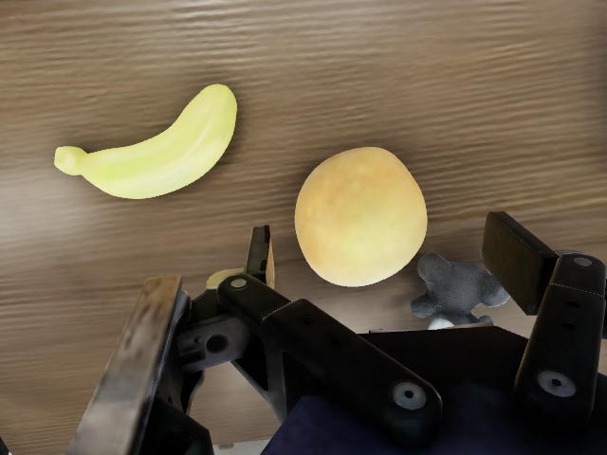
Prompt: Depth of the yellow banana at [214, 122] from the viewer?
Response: 0.189 meters

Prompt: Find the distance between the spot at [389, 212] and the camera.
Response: 0.172 meters

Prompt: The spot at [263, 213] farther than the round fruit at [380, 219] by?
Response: 0.065 meters

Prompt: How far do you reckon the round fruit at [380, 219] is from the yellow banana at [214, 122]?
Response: 0.088 meters

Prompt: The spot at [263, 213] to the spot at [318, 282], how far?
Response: 0.058 meters

